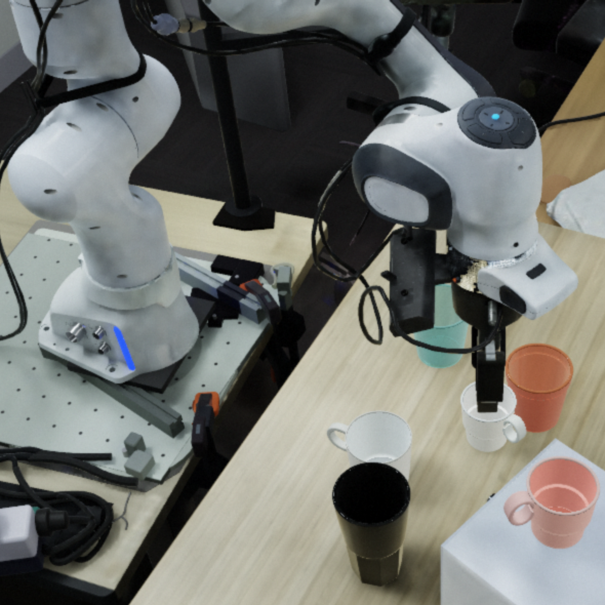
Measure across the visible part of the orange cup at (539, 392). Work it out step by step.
True span: about 10.4 cm
Edge pixels: (539, 343), (539, 432)
Apparent span = 432 - 343 = 89 px
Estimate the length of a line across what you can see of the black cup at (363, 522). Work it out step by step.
True span: about 7.1 cm
Edge pixels: (337, 519), (406, 527)
Apparent span = sqrt((406 - 337)^2 + (527 - 519)^2) = 69 px
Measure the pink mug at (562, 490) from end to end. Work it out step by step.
True span: about 7.9 cm
Edge pixels: (534, 534), (581, 461)
Apparent span = sqrt((581 - 534)^2 + (534 - 461)^2) = 87 px
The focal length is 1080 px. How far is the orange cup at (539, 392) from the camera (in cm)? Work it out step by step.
Depth = focal length * true span / apparent span = 1080 * 10.4 / 89 = 126.2 cm
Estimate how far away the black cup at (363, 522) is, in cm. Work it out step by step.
Depth = focal length * true span / apparent span = 1080 * 7.1 / 69 = 111.1 cm
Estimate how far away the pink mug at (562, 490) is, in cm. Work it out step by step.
Depth = focal length * true span / apparent span = 1080 * 7.9 / 87 = 98.1 cm
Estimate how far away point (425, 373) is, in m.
1.34
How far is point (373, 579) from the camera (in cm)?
112.8
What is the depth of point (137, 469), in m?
1.36
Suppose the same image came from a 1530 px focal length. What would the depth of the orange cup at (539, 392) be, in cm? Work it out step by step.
Depth = focal length * true span / apparent span = 1530 * 10.4 / 89 = 178.8 cm
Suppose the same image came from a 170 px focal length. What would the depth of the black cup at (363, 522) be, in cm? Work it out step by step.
Depth = focal length * true span / apparent span = 170 * 7.1 / 69 = 17.5 cm
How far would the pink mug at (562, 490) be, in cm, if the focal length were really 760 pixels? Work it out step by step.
Depth = focal length * true span / apparent span = 760 * 7.9 / 87 = 69.0 cm
